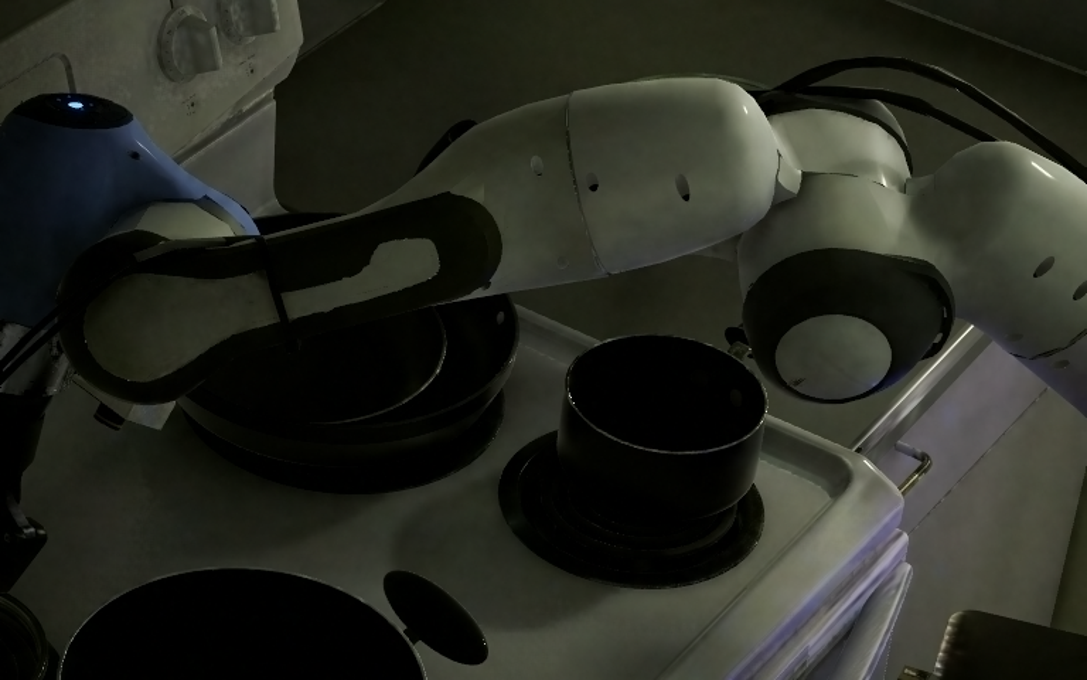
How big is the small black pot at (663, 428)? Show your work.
Physical size ≈ 15.0 cm
Edges: (557, 438), (766, 415)
Size in pixels = √((766 - 557)² + (438 - 415)²) = 210 px
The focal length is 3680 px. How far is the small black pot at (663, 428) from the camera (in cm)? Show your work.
Distance from the camera = focal length × physical size / size in pixels = 3680 × 15.0 / 210 = 262.9 cm
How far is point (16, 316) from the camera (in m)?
2.213
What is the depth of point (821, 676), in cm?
261.6
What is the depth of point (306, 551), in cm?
253.2
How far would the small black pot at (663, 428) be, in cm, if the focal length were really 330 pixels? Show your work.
Distance from the camera = focal length × physical size / size in pixels = 330 × 15.0 / 210 = 23.6 cm
